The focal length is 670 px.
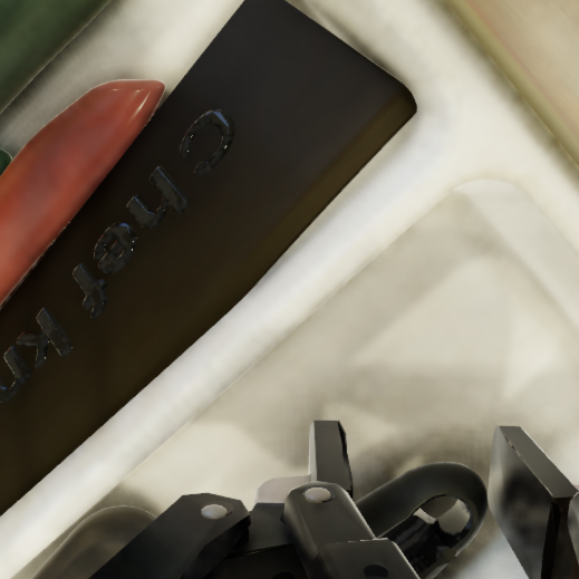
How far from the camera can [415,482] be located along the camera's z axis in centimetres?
16.0

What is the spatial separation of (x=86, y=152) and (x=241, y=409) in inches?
2.87

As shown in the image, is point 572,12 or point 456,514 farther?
point 456,514

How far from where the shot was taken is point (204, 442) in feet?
0.567

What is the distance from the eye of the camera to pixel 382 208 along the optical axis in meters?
0.115

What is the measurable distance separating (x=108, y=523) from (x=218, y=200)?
86 mm

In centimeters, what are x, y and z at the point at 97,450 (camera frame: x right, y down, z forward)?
(-3.9, 3.3, 13.4)

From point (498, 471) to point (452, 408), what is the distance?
0.020 meters

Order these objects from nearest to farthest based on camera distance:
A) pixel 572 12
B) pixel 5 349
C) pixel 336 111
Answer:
pixel 572 12, pixel 336 111, pixel 5 349

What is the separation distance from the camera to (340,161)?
129 millimetres

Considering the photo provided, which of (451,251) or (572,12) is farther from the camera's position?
(451,251)

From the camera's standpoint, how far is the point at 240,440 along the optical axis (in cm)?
17.3

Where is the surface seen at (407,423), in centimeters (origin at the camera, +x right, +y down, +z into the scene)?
(3.1, 3.5, 17.1)

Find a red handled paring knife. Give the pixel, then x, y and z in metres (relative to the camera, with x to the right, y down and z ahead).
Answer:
[10,209], at (-0.062, -0.018, 0.150)

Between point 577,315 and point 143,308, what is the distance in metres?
0.096

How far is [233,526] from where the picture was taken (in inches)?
4.30

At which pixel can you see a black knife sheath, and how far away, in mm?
(270, 98), 137 mm

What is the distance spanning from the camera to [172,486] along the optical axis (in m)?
0.176

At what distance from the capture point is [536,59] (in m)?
0.094
